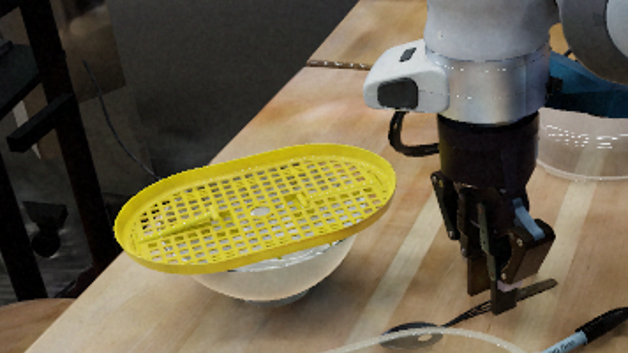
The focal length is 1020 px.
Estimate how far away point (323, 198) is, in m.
0.861
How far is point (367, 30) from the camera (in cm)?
139.2
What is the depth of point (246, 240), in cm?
81.5
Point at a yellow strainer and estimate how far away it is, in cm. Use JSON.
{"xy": [143, 202], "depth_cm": 87.1}
